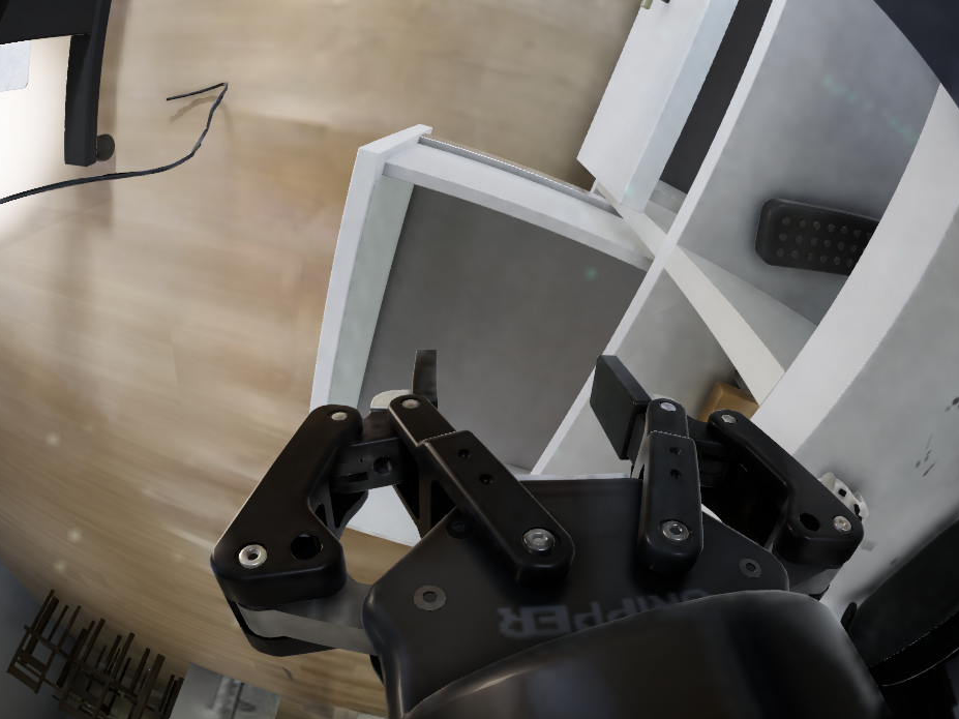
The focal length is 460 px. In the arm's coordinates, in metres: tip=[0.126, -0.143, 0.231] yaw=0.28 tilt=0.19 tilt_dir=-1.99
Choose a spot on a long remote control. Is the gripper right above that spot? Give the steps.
Long remote control: at (828, 234)
Going straight down, the gripper lands at: (512, 215)
Gap right in the picture ≈ 0.231 m
Gap up in the picture ≈ 0.050 m, ignoring height (the point only appears below the landing spot because of the viewpoint)
Picture right, in the arm's axes = (cos(yaw), sin(yaw)) = (cos(0.28), sin(0.28)) = (0.961, 0.276)
Picture up, in the arm's axes = (-sin(yaw), cos(yaw)) = (-0.276, 0.961)
Move = gap right × picture right + gap up × picture up = 0.231 × (0.961, 0.276) + 0.050 × (-0.276, 0.961) = (0.208, 0.112) m
Target = tip + move = (0.126, -0.143) + (0.208, 0.112) = (0.334, -0.031) m
Length of the move = √(0.208² + 0.112²) = 0.236 m
Lined up (within 0.02 m)? 0.236 ≥ 0.02, so no
